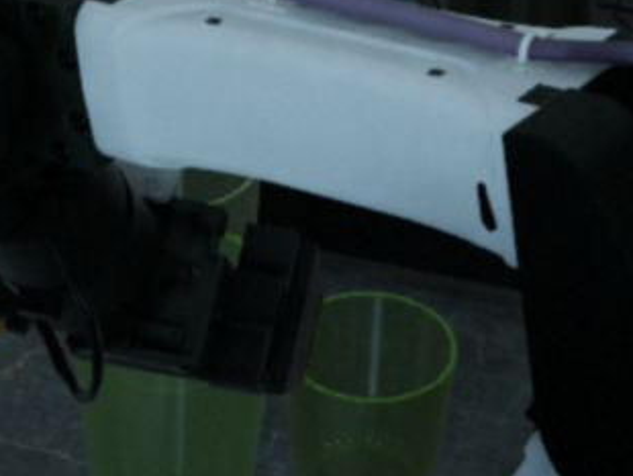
Find the depth of the small green clear cup located at (380, 434). Give it in m. Leave out the unit. 1.32
From where the camera stands, is the point at (166, 139) or the point at (335, 233) closer? point at (166, 139)
Could you estimate how much farther the point at (505, 442) is from the camera than the point at (529, 295) in m? Leave out the unit. 0.55
The point at (160, 217) — depth in m? Leave out the unit. 1.15
